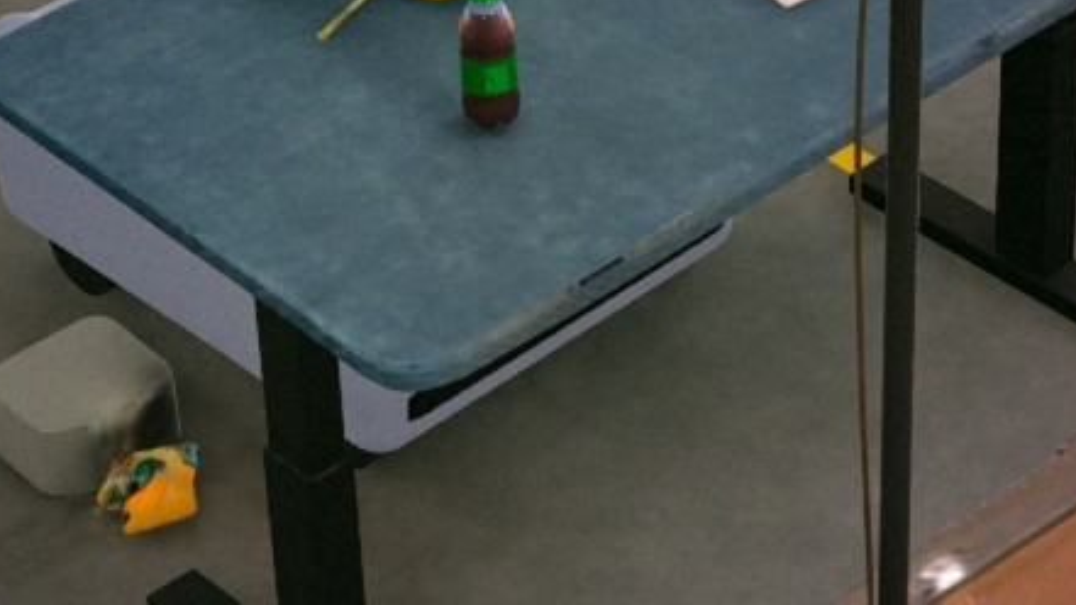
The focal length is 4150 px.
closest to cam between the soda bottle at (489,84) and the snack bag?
The soda bottle.
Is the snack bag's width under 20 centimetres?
Yes.
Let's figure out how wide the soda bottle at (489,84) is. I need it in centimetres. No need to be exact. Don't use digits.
Six centimetres.
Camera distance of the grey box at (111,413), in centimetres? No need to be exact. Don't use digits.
Four hundred seventy-seven centimetres.
